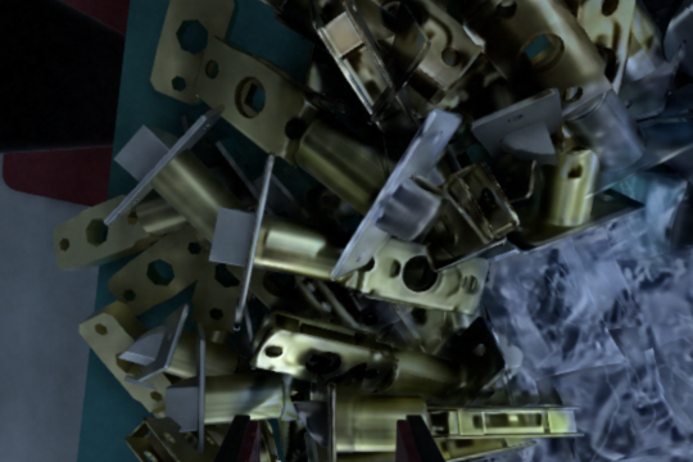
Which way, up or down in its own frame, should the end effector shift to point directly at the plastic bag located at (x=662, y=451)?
Down
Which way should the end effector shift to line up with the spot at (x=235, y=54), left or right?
Left
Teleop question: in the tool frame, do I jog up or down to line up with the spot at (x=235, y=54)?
Up
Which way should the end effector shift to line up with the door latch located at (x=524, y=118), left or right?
Right
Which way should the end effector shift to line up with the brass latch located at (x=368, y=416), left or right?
Right
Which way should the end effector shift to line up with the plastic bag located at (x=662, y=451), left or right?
Right
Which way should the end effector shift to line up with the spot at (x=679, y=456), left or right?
Right
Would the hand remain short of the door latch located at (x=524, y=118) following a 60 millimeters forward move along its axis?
No
